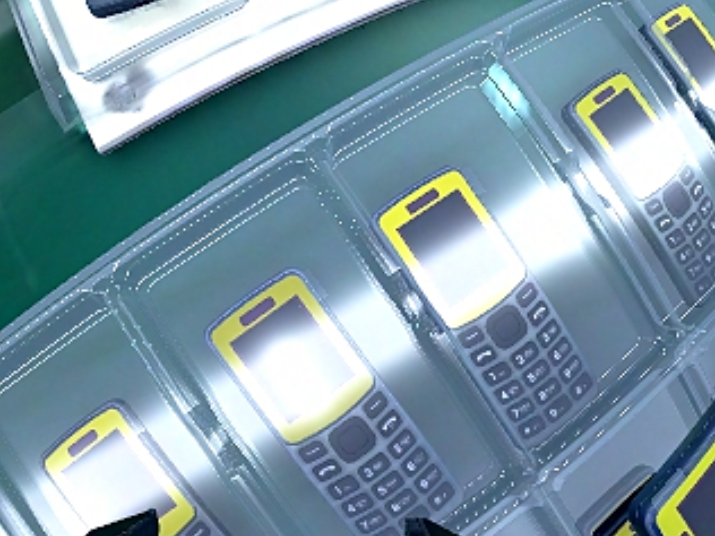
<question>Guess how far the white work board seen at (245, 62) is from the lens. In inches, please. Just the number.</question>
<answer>9.2</answer>
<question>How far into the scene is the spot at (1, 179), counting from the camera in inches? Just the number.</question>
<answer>8.9</answer>
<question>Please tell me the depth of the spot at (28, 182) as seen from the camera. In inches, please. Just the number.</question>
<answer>9.0</answer>
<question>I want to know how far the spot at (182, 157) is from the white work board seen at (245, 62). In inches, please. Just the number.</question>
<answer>2.0</answer>
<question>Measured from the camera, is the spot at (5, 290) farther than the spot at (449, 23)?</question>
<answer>no</answer>
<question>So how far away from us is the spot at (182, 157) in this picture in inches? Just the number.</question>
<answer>9.4</answer>
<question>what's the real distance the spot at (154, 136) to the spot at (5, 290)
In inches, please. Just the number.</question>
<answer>3.8</answer>
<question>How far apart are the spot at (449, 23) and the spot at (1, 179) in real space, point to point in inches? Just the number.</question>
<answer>9.0</answer>
